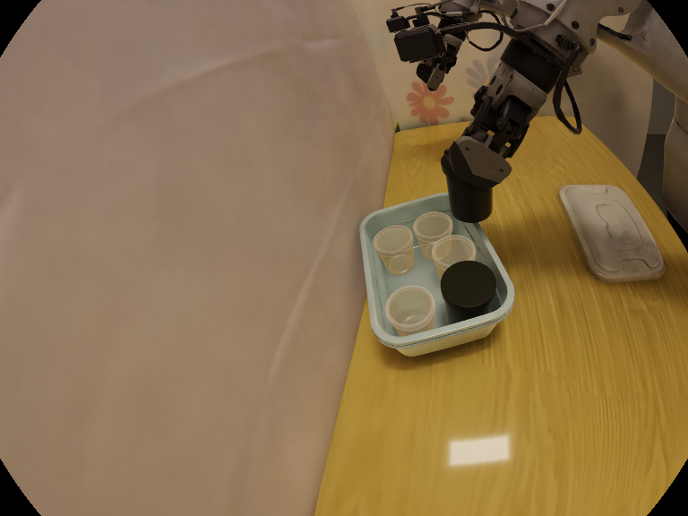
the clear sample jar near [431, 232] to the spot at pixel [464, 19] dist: 391 mm
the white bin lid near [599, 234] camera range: 298 mm
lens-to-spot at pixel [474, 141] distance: 208 mm
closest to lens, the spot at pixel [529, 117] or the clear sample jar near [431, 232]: the spot at pixel [529, 117]
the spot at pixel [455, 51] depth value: 367 mm
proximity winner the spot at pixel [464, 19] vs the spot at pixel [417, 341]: the spot at pixel [417, 341]
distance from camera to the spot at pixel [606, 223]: 302 mm
